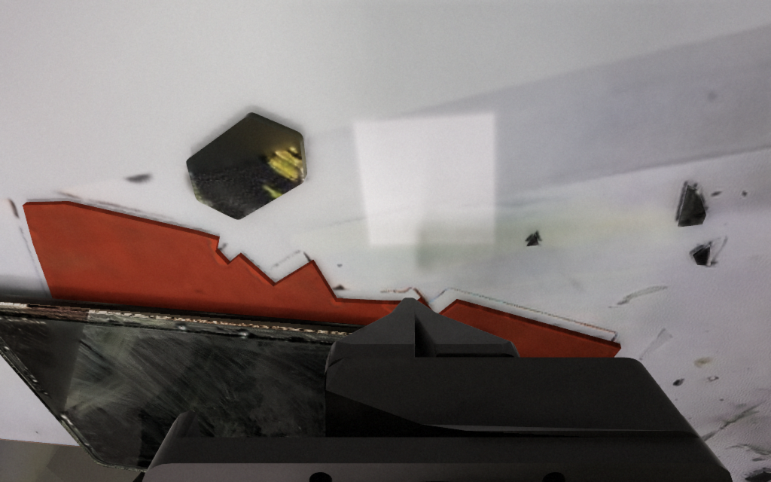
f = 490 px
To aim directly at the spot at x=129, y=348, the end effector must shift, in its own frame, down.
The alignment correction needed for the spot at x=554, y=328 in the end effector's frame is 2.4 inches to the right and 0.6 inches down.
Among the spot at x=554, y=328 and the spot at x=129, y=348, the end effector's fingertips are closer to the spot at x=554, y=328.
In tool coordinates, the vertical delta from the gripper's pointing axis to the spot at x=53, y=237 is 0.6 inches up.
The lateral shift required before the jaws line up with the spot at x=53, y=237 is 6.2 inches to the left.
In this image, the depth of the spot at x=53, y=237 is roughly 8.6 inches.
